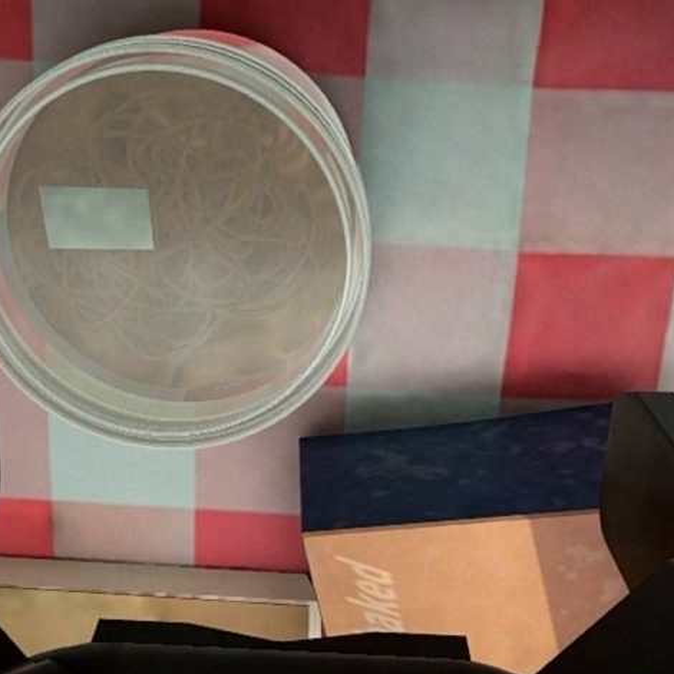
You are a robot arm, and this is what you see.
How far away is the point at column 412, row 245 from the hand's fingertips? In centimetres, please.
Around 12.6cm.
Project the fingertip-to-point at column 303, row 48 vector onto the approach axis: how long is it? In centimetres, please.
Around 12.7cm.
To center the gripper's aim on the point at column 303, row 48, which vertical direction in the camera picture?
Up.
